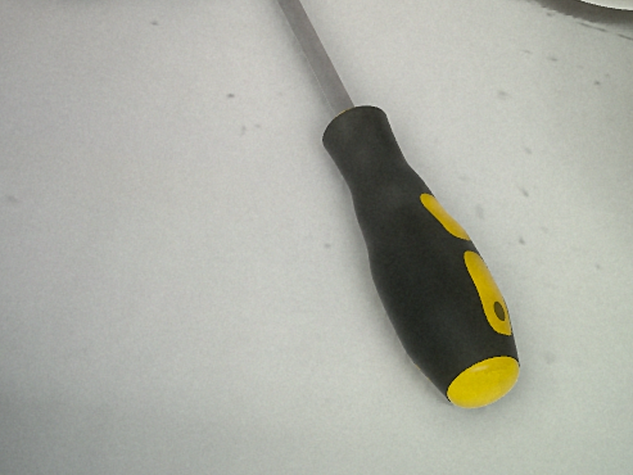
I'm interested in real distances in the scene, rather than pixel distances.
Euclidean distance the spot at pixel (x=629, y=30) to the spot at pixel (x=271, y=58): 102 mm
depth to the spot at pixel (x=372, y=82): 393 mm
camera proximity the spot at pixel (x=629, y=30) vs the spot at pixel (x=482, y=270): the spot at pixel (x=482, y=270)
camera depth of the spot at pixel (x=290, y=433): 338 mm
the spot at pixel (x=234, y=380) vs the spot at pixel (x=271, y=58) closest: the spot at pixel (x=234, y=380)
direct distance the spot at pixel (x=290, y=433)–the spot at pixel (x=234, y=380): 20 mm
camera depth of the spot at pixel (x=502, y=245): 364 mm
